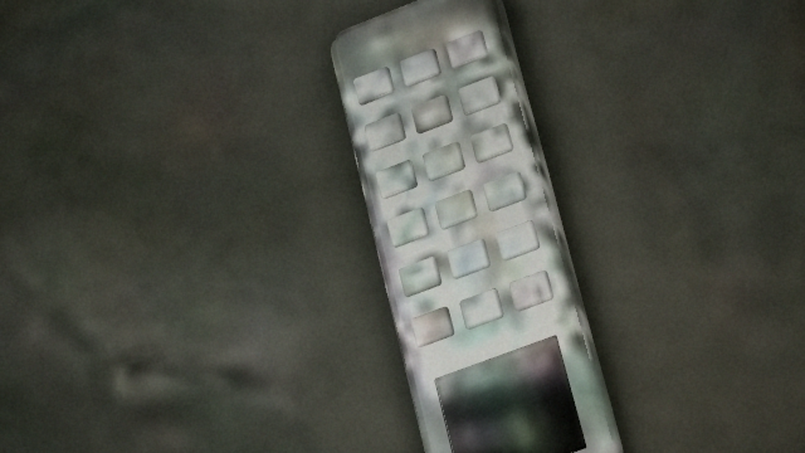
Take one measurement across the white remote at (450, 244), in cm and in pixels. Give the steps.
True size ~ 4.7 cm
Edges: (380, 263), (559, 215)
Apparent size = sqrt((559 - 380)**2 + (263 - 215)**2) = 185 px
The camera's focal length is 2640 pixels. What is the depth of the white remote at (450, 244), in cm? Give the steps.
Depth = focal length * true size / apparent size = 2640 * 4.7 / 185 = 67.1 cm
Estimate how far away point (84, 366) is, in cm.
66.1
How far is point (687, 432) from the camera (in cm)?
61.6
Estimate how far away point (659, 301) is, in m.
0.632
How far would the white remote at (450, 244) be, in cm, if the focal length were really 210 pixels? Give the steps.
Depth = focal length * true size / apparent size = 210 * 4.7 / 185 = 5.3 cm
